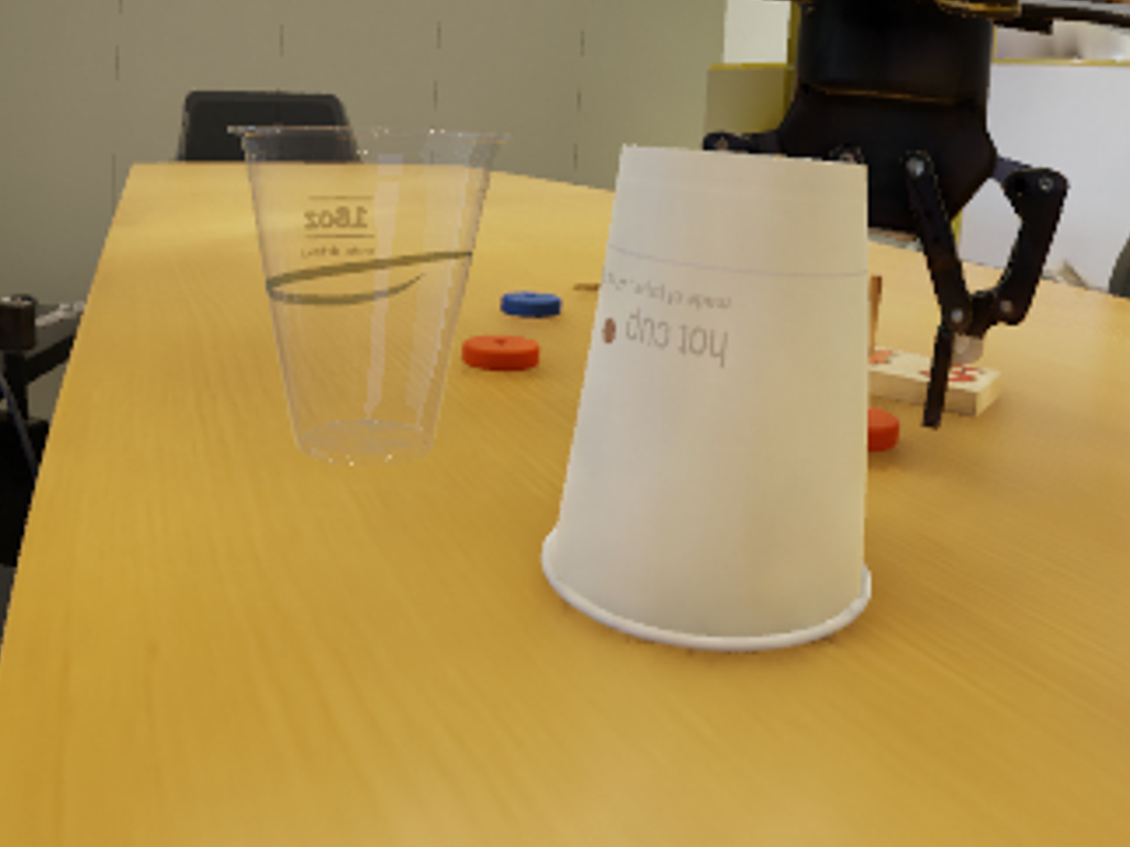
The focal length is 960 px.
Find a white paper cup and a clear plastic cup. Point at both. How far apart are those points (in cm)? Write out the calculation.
White paper cup: pixel (739, 474), depth ~ 20.5 cm
Clear plastic cup: pixel (404, 201), depth ~ 28.0 cm
Offset in the image plane ~ 11.0 cm
Depth offset = 28.0 - 20.5 = 7.5 cm
Total distance = sqrt(offset in the image plane**2 + depth offset**2) = sqrt(11.0**2 + 7.5**2) = 13.3 cm
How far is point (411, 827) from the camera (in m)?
0.144
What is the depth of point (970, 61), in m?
0.308
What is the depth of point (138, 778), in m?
0.145
